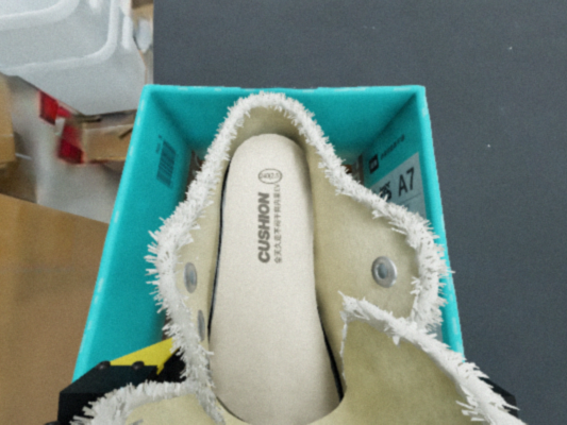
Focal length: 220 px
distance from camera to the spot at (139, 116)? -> 15.9 centimetres.
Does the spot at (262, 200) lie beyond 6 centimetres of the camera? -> Yes.
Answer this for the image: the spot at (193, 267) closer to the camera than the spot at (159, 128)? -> Yes.
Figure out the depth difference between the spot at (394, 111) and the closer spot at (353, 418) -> 12.3 centimetres.
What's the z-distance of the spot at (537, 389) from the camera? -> 26.5 centimetres.
